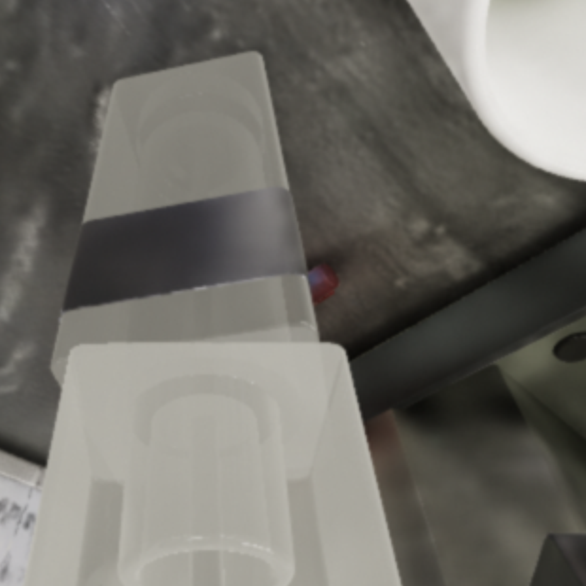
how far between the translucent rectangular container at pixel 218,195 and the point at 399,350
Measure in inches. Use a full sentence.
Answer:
A string stretched from the translucent rectangular container at pixel 218,195 to the point at 399,350 would measure 6.1in.
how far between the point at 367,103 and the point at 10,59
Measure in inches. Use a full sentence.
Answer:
A string stretched from the point at 367,103 to the point at 10,59 would measure 4.4in.
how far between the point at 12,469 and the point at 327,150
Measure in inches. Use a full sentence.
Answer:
A string stretched from the point at 12,469 to the point at 327,150 would measure 9.3in.
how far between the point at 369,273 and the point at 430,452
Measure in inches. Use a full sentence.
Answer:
A string stretched from the point at 369,273 to the point at 430,452 would measure 2.7in.
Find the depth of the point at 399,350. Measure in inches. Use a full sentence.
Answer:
The depth of the point at 399,350 is 10.4in.
